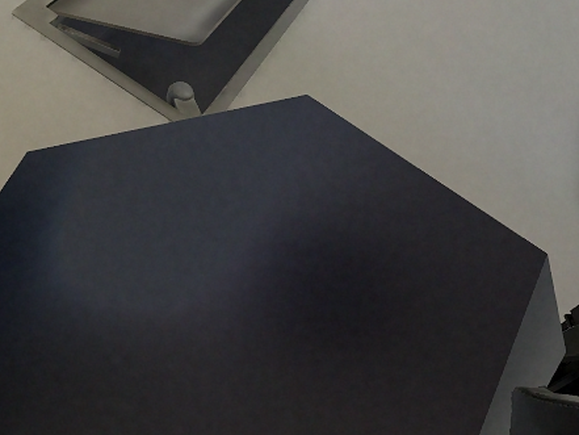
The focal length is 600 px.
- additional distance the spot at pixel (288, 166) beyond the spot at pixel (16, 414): 51mm
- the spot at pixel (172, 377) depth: 158mm
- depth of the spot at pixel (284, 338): 164mm
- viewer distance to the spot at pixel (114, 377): 158mm
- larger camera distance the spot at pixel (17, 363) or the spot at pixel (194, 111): the spot at pixel (194, 111)
